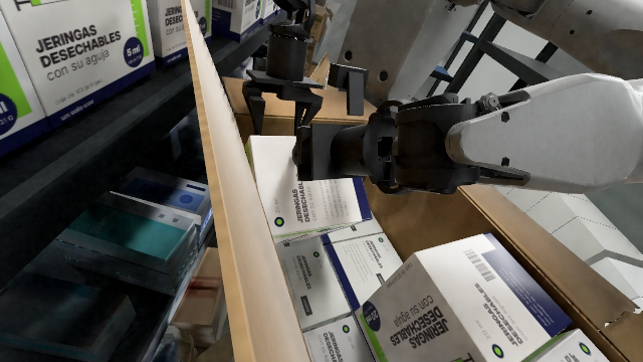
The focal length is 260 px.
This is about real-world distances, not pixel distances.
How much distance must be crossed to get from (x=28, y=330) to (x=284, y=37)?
2.530ft

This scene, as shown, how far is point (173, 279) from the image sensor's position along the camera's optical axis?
70.8 cm

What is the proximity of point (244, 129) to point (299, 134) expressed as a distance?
0.202m

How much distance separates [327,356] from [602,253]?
4.452 feet

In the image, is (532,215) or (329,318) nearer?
(329,318)

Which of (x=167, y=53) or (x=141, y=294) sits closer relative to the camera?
(x=167, y=53)

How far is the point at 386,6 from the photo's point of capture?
600mm

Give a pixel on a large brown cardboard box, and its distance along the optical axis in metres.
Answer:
[257,315], 0.076 metres

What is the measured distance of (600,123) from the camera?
0.190m

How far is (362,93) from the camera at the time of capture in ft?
0.990

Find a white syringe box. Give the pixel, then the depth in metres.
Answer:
(493, 291), 0.345 metres

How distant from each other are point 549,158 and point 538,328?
0.885 feet

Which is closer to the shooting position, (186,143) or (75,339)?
(75,339)

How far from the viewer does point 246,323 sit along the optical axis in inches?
2.39

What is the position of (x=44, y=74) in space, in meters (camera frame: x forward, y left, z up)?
(0.277, 0.298, 0.114)

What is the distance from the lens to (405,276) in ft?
1.215

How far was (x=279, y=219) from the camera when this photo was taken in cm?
35.2

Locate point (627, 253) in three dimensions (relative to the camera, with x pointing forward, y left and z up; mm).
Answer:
(1100, -1309, -312)

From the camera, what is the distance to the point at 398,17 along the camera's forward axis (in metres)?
0.592
